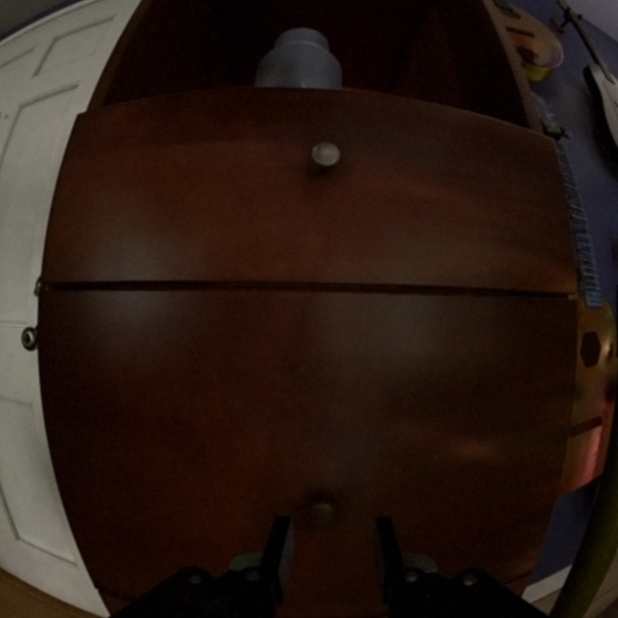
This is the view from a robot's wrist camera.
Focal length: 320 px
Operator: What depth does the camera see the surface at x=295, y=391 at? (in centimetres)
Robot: 15.5 centimetres from the camera.
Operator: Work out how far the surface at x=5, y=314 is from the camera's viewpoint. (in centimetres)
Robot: That's 56.6 centimetres.
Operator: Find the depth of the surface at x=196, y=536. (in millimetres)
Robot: It's roughly 149 millimetres from the lens.
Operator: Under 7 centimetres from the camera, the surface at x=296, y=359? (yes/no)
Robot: no
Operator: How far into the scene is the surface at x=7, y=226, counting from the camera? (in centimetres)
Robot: Depth: 57.3 centimetres.
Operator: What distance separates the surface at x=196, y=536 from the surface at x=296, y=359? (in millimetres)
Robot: approx 126 millimetres
